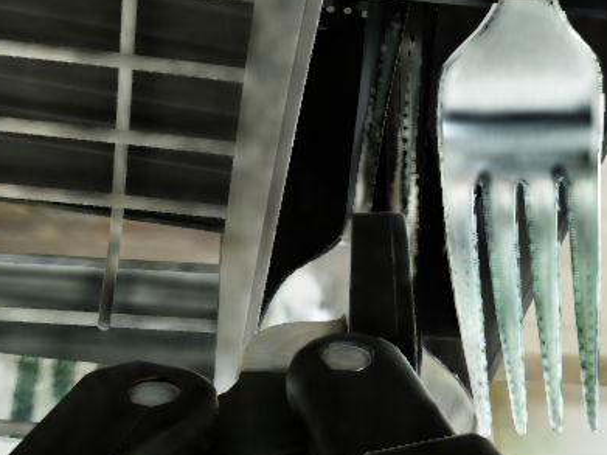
How far are the spot at pixel (104, 5) and the silver fork at pixel (517, 111) from each other?
About 167 millimetres apart.
Which one is more distant from the lens: the silver fork at pixel (517, 111) or the spot at pixel (204, 435)?
It would be the silver fork at pixel (517, 111).
The spot at pixel (0, 404) or the spot at pixel (343, 435): which one is farther away from the camera?
The spot at pixel (0, 404), by depth.
How far into the scene is the spot at pixel (379, 128), counting from the camera?
250 millimetres, roughly.
